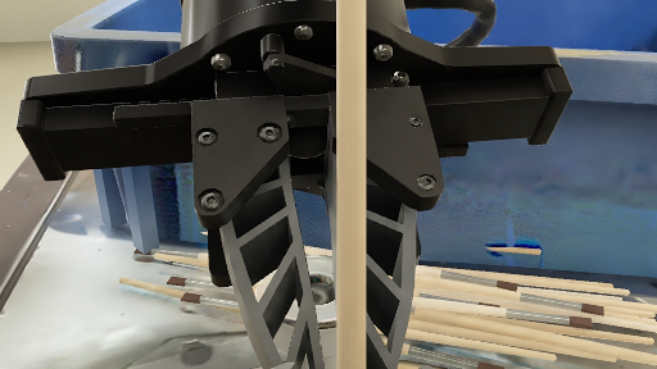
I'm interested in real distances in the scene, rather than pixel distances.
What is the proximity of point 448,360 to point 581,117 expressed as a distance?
0.130m

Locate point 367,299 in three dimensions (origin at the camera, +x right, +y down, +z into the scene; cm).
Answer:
(0.9, 2.7, 16.1)

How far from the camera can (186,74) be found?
17.0cm

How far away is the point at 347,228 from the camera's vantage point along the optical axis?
0.322 ft

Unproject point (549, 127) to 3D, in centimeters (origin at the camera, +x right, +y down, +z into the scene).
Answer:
(6.2, -1.6, 19.2)

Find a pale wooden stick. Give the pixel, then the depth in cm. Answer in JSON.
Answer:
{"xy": [345, 80], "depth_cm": 8.6}

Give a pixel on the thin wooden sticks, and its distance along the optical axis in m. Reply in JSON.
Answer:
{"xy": [454, 291], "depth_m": 0.341}

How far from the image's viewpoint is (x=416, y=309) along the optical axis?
0.326 metres

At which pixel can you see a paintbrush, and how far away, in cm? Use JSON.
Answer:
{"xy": [457, 363], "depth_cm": 30.2}

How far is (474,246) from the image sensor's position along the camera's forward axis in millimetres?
369

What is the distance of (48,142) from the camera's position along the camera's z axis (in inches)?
6.83

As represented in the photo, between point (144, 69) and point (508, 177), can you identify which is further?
point (508, 177)

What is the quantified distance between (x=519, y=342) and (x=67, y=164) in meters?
0.216

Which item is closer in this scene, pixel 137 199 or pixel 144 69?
pixel 144 69

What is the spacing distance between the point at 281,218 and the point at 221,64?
0.138 ft

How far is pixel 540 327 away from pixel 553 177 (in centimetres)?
7.6

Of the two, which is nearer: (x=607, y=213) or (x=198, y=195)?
(x=198, y=195)

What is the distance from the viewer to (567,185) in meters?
0.343

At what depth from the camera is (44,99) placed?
0.563 feet

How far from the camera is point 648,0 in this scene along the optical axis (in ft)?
1.844
